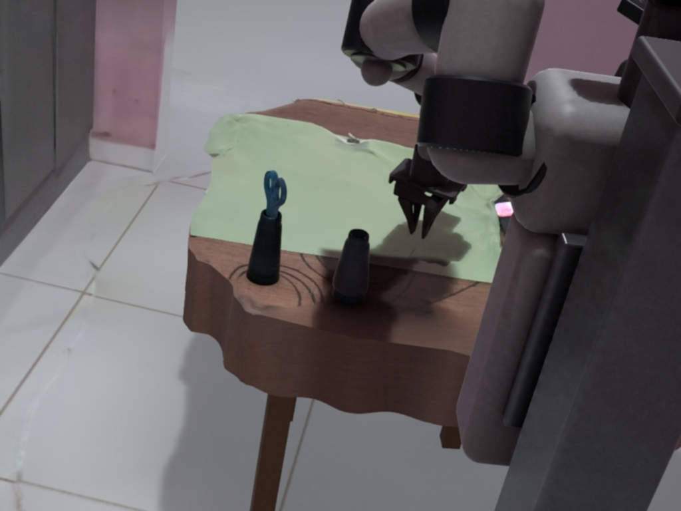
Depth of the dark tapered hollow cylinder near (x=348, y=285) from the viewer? Approximately 1.40 meters.
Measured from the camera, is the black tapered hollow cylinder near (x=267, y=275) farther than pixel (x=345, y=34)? Yes.
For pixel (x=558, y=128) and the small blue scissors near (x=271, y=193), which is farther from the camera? The small blue scissors near (x=271, y=193).
